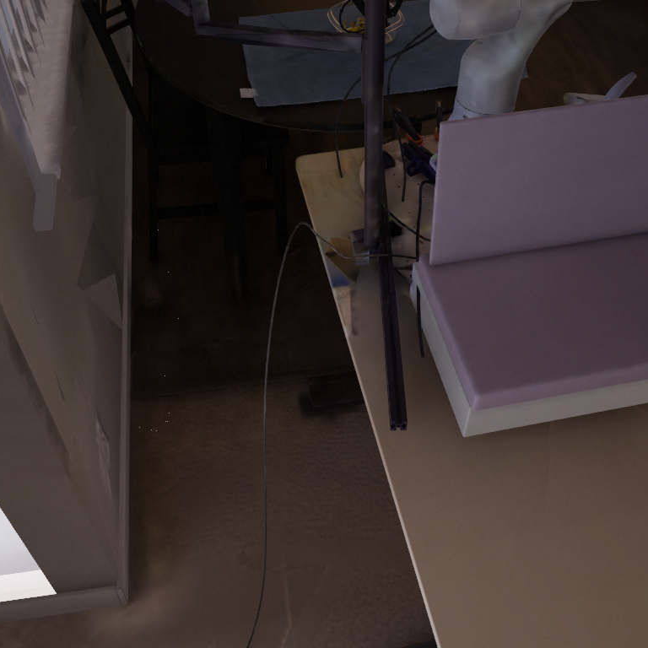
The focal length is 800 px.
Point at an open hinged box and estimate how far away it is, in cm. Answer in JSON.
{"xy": [534, 307], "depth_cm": 120.9}
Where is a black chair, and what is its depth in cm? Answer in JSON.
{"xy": [169, 131], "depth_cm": 224.7}
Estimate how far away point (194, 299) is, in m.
2.429
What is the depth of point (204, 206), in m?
2.403
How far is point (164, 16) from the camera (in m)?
2.069
